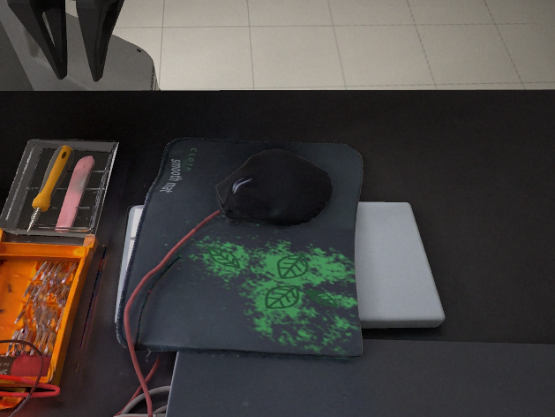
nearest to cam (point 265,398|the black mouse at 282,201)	Point 265,398
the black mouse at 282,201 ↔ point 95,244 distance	18.1 centimetres
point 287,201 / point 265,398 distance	17.9 centimetres
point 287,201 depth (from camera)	47.4 centimetres
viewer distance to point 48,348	42.7 centimetres
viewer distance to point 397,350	42.5 centimetres
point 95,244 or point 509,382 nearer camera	Point 509,382
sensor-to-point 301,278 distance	45.0 centimetres
